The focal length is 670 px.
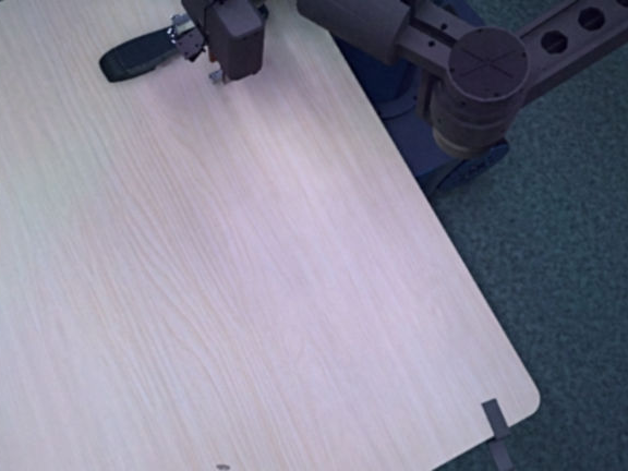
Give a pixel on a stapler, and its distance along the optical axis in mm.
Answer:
(159, 47), 900 mm

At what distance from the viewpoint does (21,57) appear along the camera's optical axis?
35.02 inches

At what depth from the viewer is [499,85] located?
528 mm

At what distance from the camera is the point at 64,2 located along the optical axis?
3.035ft

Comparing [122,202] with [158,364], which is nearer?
[158,364]

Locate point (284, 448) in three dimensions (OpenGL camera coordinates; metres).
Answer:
(-0.034, -0.243, -0.765)

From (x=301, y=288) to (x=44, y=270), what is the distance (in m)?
0.312

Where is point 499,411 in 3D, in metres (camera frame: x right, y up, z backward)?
(0.222, -0.210, -0.805)

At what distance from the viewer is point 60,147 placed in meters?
0.853

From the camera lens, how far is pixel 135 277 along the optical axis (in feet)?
2.655

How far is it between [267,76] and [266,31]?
7.5 cm

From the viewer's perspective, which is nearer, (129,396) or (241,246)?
(129,396)

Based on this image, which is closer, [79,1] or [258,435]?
[258,435]

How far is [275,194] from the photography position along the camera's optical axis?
2.844 feet

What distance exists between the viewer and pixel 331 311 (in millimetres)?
824

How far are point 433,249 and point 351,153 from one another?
6.60 inches

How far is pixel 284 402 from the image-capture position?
2.563 feet

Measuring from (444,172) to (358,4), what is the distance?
93.5 cm
